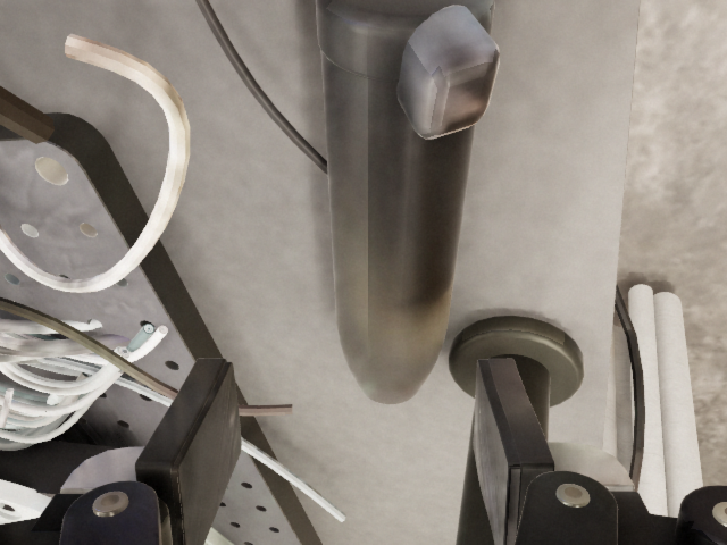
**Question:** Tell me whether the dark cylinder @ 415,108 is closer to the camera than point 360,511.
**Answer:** Yes

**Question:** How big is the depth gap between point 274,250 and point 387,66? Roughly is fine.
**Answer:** 4 inches

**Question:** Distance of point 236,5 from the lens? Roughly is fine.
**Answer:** 7 inches

